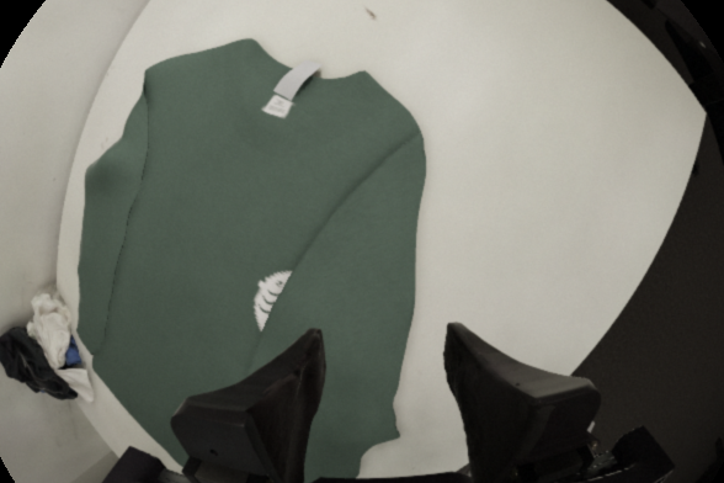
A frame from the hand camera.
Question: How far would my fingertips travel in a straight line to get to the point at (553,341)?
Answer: about 19.3 centimeters

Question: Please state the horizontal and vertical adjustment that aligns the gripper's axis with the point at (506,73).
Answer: right by 10.6 centimeters, up by 16.9 centimeters

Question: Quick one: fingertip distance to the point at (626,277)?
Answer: about 25.0 centimeters

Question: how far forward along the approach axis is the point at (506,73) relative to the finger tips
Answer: about 12.5 centimeters

